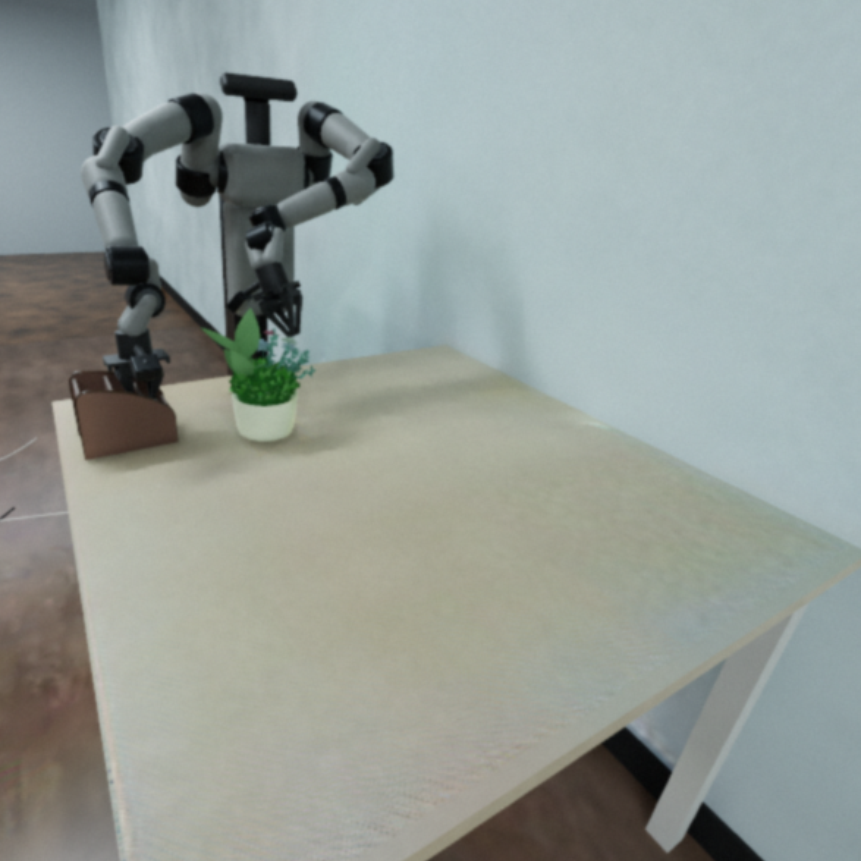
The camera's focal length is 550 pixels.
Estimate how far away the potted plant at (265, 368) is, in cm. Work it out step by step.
Actual size ≈ 23.5 cm
Edge pixels: (246, 314), (289, 434)
Size in the image = √((289 − 246)² + (434 − 314)²) = 127 px
Distance = focal length × actual size ÷ size in the image = 550 × 23.5 ÷ 127 = 101.8 cm
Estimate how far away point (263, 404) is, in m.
0.99
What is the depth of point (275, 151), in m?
1.29
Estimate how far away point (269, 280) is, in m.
1.06
